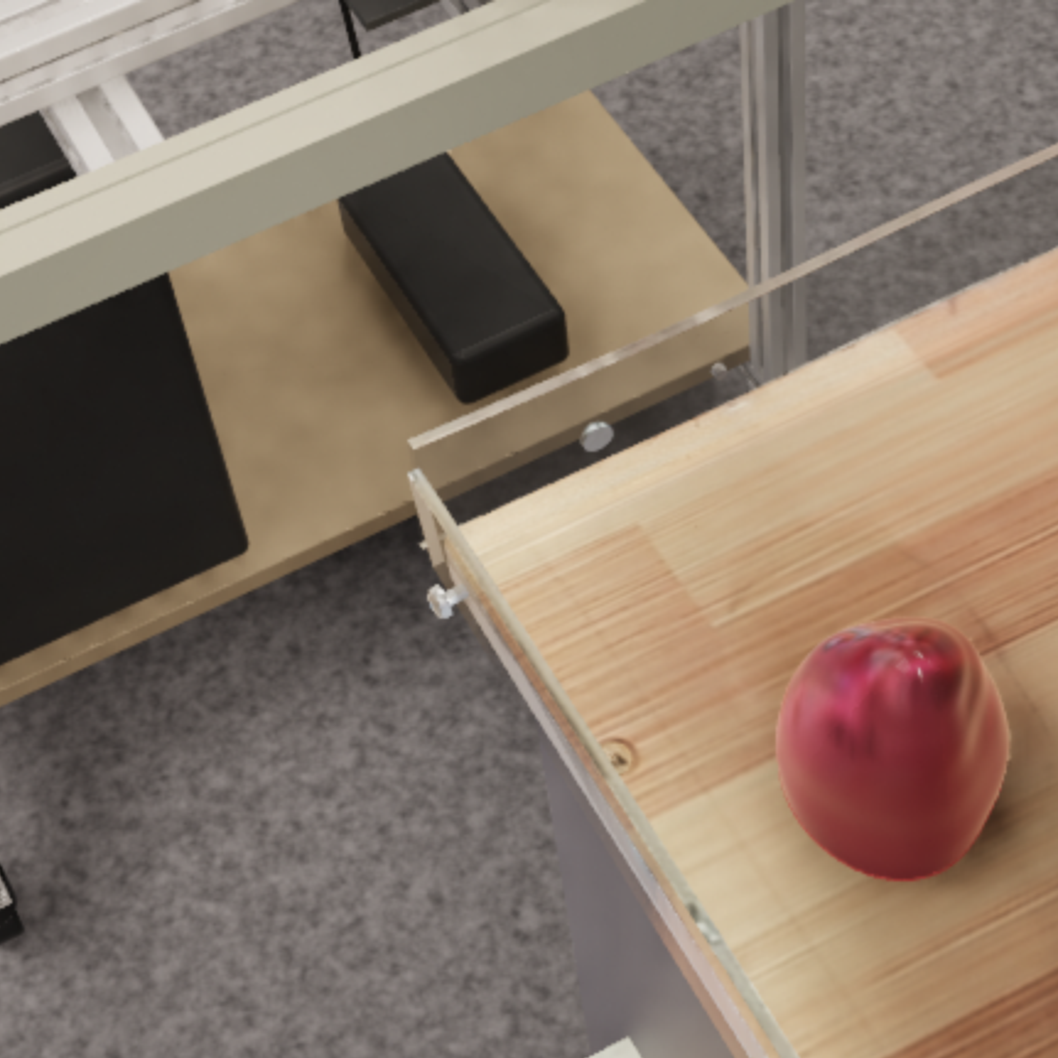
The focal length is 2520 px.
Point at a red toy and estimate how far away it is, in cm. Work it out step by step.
Position in the image: (934, 722)
Edges: (892, 618), (892, 881)
Size in the image = 881 - 618 = 263 px
True size: about 4.8 cm
Distance = focal length * true size / size in the image = 2520 * 4.8 / 263 = 46.0 cm
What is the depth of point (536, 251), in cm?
125.0
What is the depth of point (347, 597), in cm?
124.8
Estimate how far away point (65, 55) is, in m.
0.616
